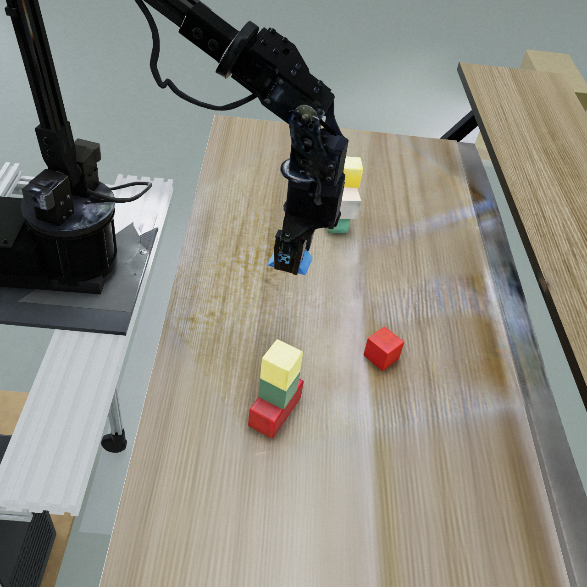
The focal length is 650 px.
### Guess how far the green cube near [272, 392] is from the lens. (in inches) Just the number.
24.5

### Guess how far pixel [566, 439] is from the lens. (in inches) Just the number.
26.2

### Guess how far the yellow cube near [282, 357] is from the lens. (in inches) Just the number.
23.6

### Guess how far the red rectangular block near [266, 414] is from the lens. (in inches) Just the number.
24.7

